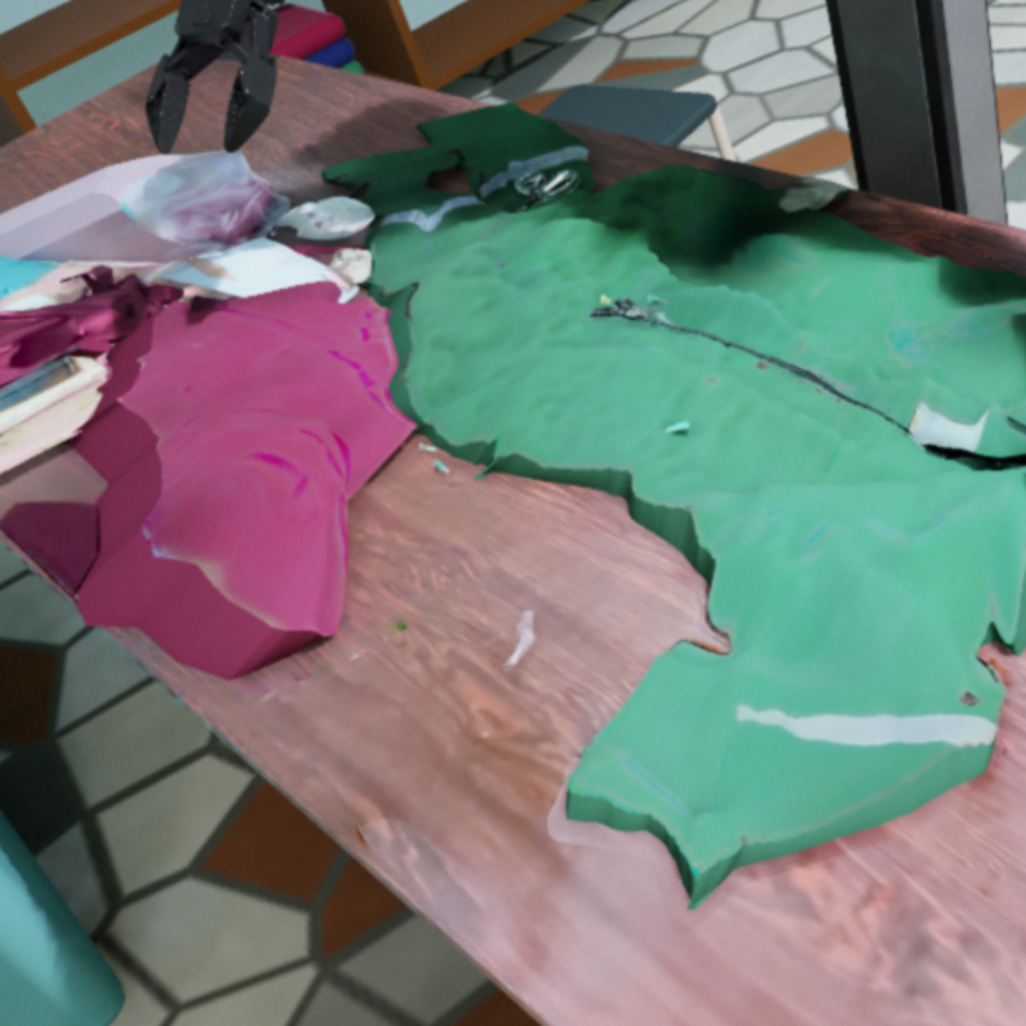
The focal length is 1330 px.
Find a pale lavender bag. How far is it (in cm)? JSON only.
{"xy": [195, 221], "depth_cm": 165.8}
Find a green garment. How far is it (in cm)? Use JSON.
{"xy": [855, 444], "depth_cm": 111.3}
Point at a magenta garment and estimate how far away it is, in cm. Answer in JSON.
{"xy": [225, 436], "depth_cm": 127.8}
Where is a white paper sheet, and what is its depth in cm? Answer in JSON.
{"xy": [282, 267], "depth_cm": 161.7}
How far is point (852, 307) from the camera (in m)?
1.25
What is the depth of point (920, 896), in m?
0.80
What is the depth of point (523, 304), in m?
1.35
